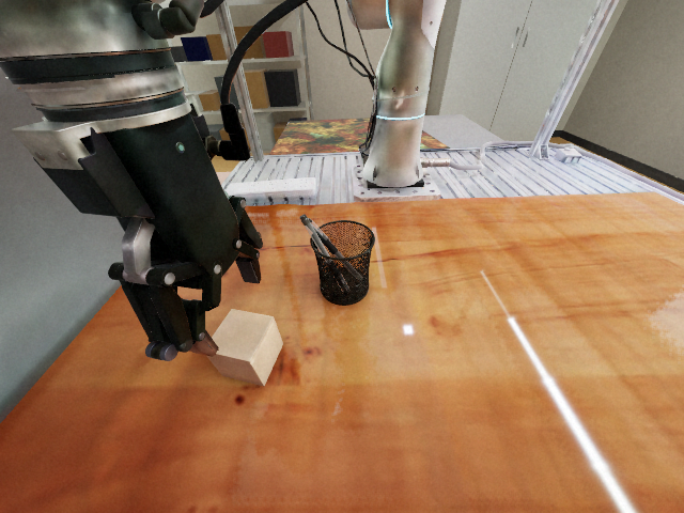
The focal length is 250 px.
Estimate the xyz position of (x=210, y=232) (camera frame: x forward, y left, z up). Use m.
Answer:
(0.181, 0.096, 0.017)

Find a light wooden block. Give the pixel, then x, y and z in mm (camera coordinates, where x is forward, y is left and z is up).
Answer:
(244, 336), at (285, 112, -91)

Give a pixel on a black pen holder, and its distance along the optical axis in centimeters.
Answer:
[337,299], 39.9 centimeters

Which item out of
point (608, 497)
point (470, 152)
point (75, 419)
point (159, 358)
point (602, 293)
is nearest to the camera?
point (159, 358)

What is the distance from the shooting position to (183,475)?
0.801 feet

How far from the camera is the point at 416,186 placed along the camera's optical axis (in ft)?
2.151

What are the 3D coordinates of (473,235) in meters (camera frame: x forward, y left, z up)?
(0.516, -0.273, 0.043)

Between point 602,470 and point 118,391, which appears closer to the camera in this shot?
point 602,470

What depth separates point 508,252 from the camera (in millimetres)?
473

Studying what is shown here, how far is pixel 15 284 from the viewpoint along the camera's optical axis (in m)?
0.301

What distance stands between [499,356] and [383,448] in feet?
0.615

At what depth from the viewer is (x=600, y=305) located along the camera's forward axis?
1.235 ft

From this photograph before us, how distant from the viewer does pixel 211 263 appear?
0.188 meters

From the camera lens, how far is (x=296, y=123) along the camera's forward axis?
1.671 metres

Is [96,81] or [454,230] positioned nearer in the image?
[96,81]

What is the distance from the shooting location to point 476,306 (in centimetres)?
38.3

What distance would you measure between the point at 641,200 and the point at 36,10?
972mm

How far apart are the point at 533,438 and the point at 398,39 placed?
64.7 centimetres

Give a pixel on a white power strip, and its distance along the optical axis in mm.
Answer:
[302,188], 643 mm

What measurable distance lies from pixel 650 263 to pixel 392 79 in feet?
1.907
